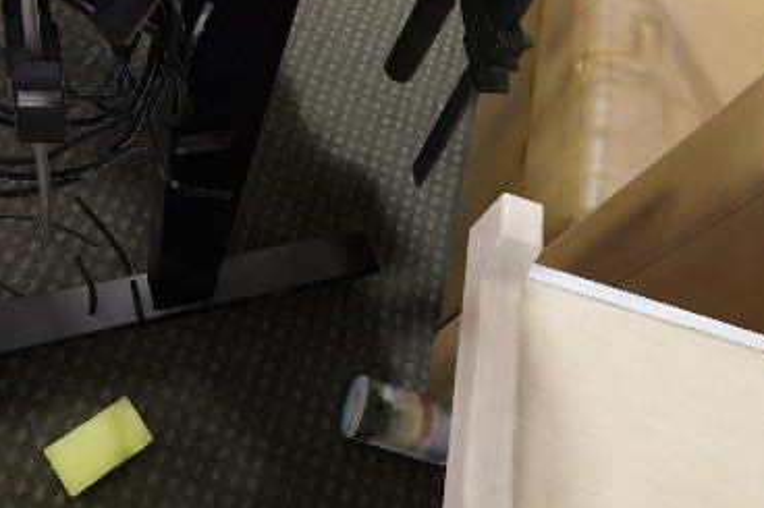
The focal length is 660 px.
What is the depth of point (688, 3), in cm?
85.5
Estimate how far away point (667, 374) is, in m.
0.292
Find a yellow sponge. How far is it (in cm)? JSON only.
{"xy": [75, 457], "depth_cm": 82.0}
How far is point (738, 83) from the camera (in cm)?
79.4
